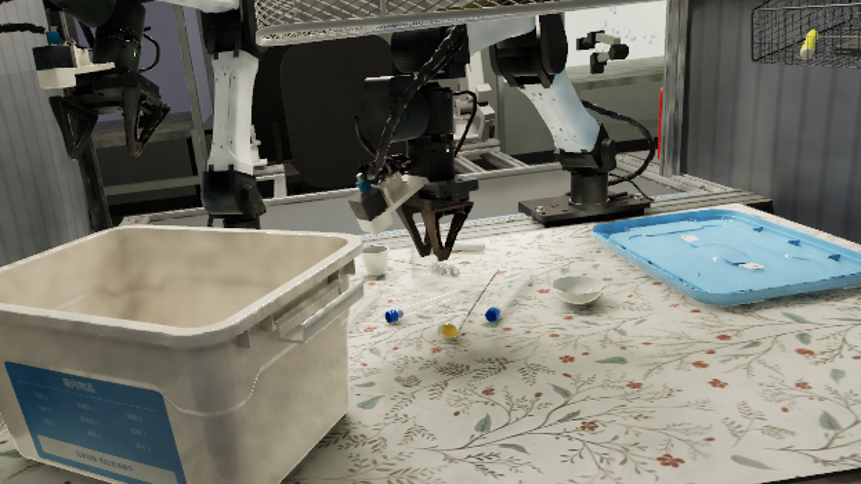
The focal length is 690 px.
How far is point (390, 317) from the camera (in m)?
0.879
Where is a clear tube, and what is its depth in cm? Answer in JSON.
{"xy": [418, 307], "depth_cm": 88.4}
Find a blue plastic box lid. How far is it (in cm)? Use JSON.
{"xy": [724, 275], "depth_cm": 88.9}
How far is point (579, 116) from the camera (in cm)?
109.1
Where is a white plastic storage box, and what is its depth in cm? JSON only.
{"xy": [252, 336], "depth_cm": 50.0}
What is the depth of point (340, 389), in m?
0.644
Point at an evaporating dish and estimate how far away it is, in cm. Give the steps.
Pixel: (574, 285)
Opposite edges: (552, 289), (603, 289)
Span in the image = 603 - 552 = 51 px
True span ≈ 6.1 cm
Depth = focal length * true span / span in the image = 690 * 6.1 / 51 = 82.5 cm
